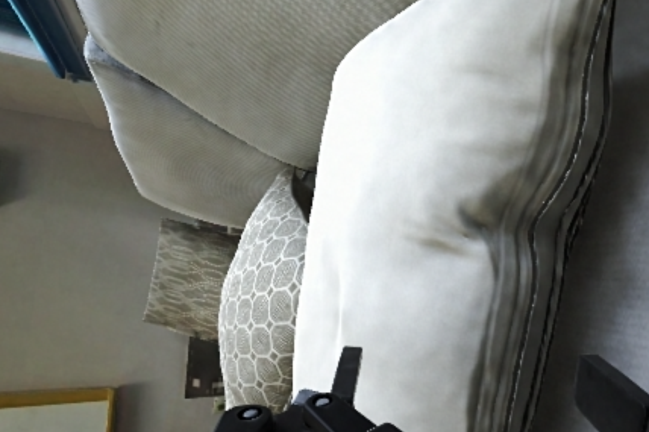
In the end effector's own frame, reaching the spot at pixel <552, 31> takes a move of 1.5in to the right, 5.3in up and 1.2in forward.
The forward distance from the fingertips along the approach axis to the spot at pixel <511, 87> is 1.3in.
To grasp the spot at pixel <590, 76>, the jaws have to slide right.
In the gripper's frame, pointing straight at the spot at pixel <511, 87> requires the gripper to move up.
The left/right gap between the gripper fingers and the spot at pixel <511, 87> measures 1.0in to the right.
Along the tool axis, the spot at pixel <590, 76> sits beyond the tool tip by 1.3in.
